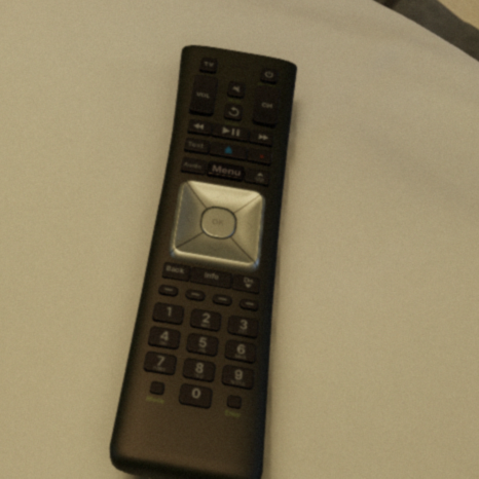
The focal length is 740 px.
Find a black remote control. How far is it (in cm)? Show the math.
Position in the image: (229, 131)
Edges: (148, 259), (275, 270)
Size in the image = √((275 - 148)² + (270 - 259)²) = 127 px
Real size ≈ 4.7 cm
Distance = focal length · real size / size in the image = 740 · 4.7 / 127 = 27.4 cm
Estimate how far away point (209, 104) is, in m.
0.306
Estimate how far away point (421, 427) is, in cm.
25.9
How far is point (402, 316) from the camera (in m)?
0.282
